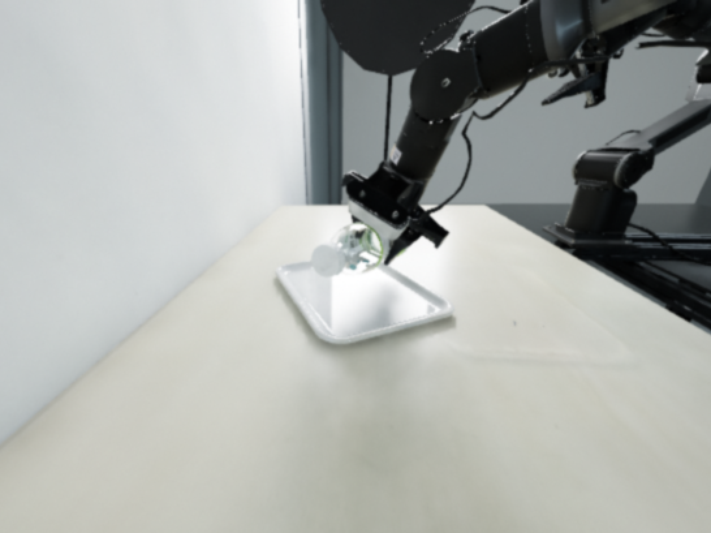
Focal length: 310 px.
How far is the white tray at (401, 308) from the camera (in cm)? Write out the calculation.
True size ≈ 21.7 cm
Opposite edges: (294, 301), (452, 303)
Size in pixels = √((452 - 294)² + (303 - 301)²) = 158 px
Distance from the camera = focal length · true size / size in pixels = 310 · 21.7 / 158 = 42.6 cm
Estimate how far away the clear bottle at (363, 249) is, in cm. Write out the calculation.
True size ≈ 6.6 cm
Opposite edges: (352, 224), (372, 270)
Size in pixels = √((372 - 352)² + (270 - 224)²) = 50 px
Distance from the camera = focal length · true size / size in pixels = 310 · 6.6 / 50 = 40.9 cm
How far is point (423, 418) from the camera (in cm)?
26.8
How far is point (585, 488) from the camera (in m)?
0.213
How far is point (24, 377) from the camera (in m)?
0.273
